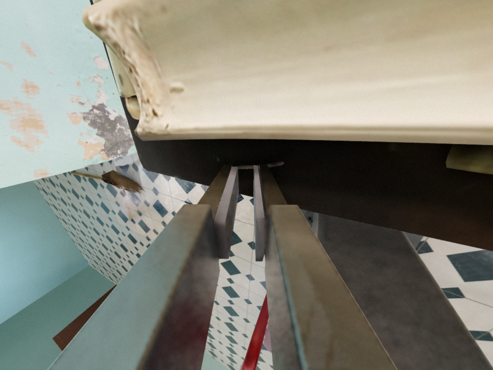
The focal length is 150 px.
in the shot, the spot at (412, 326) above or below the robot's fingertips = Below.
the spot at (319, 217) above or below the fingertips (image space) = Below.
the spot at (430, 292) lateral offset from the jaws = Right: 0.238 m.
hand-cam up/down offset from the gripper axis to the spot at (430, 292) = Down: 0.180 m.
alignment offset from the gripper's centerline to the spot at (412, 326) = Right: 0.183 m / down: 0.181 m.
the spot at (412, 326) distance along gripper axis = 0.014 m.
